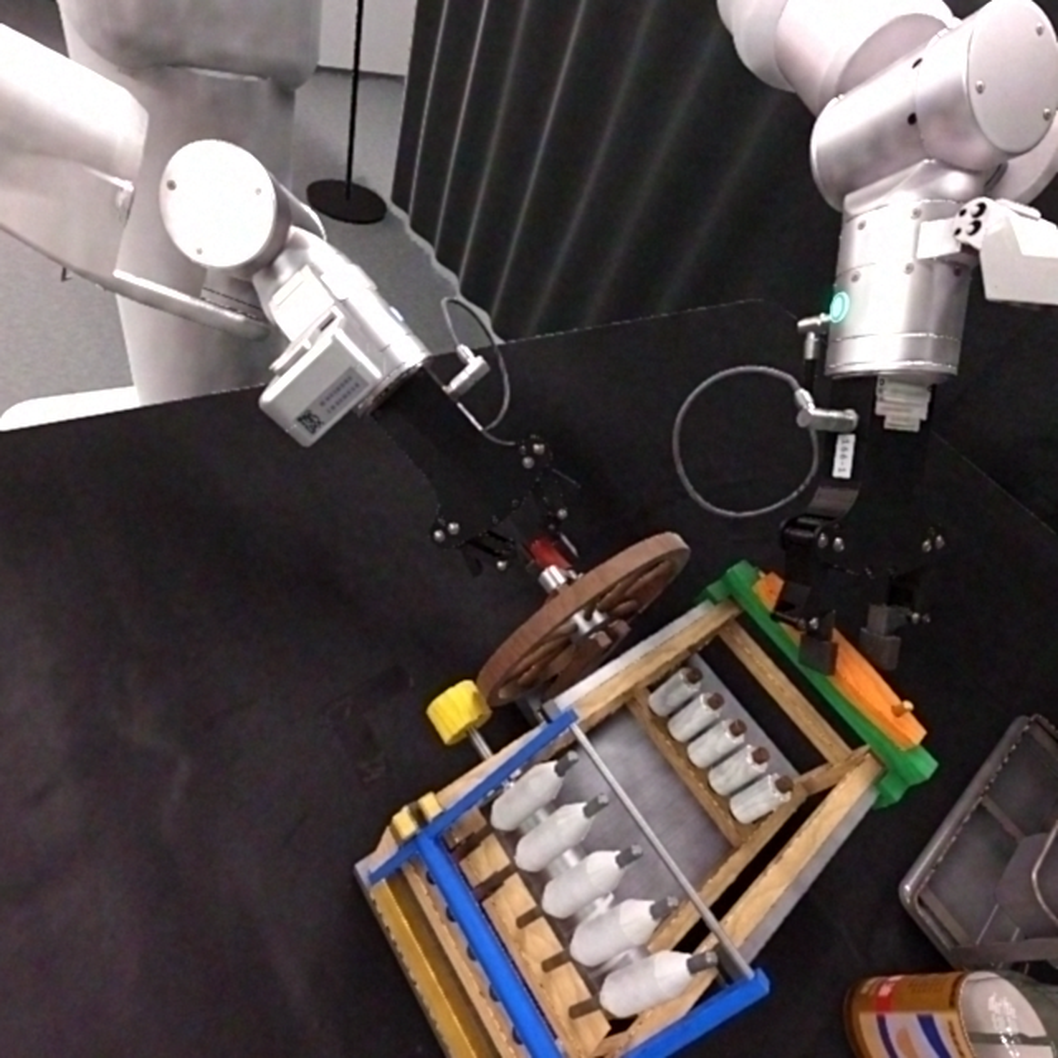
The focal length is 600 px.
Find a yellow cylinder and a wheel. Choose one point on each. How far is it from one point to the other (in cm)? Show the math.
Yellow cylinder: at (468, 711), depth ~ 30.4 cm
Wheel: at (495, 685), depth ~ 28.5 cm
Difference in the image plane ~ 2.3 cm
Depth difference = 30.4 - 28.5 = 1.9 cm
Distance = sqrt(difference in the image plane**2 + depth difference**2) = sqrt(2.3**2 + 1.9**2) = 3.0 cm
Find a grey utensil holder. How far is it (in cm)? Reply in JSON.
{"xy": [1017, 949], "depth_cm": 31.7}
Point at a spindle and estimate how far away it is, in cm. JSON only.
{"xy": [519, 810], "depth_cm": 22.8}
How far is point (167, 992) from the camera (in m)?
0.258
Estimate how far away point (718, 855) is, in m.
0.347
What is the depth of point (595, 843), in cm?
33.1
